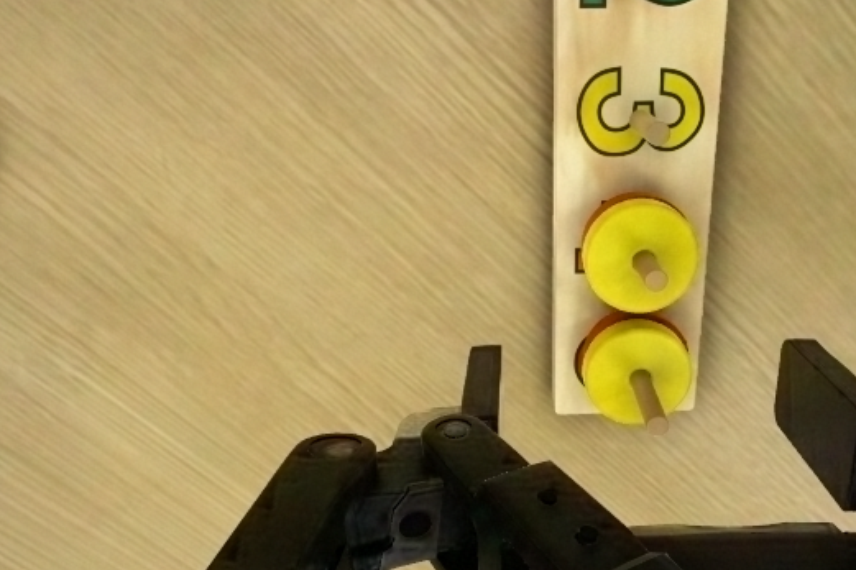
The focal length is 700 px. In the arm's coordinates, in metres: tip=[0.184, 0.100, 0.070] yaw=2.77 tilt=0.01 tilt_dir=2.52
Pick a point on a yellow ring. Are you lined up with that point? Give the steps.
Yellow ring: pixel (662, 220)
Spot straight below the gripper: (599, 288)
Error right in the image ≈ 0.019 m
Error up in the image ≈ 0.022 m
Image right, in the arm's axes = (cos(yaw), sin(yaw)) = (cos(2.77), sin(2.77)) = (-0.932, 0.363)
Image up, in the arm's axes = (-sin(yaw), cos(yaw)) = (-0.363, -0.932)
Move = error right × image right + error up × image up = 0.019 × (-0.932, 0.363) + 0.022 × (-0.363, -0.932) = (-0.026, -0.014) m
Target = tip + move = (0.184, 0.100) + (-0.026, -0.014) = (0.158, 0.086) m
Length of the move = √((-0.026)² + (-0.014)²) = 0.030 m
Lined up (within 0.02 m)? 0.030 ≥ 0.02, so no
